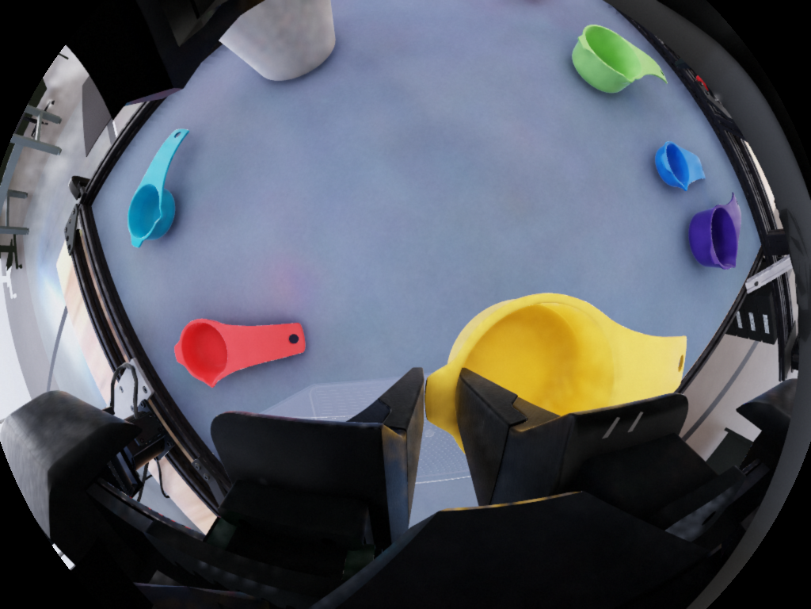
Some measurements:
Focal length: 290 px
### Current distance from fingertips to the green measuring cup at [619, 57] in centimetres? A rough figure will do. Tell me briefly.
Approximately 41cm.

### Is the purple measuring cup at [708, 226] right of the gripper or left of it? Tell me briefly.
From what I can see, right.

### Give the lateral move that would center the gripper on the blue measuring cup at [671, 163]. [centimetres] A rough figure will do. Tell me briefly.
Something like 30cm right.

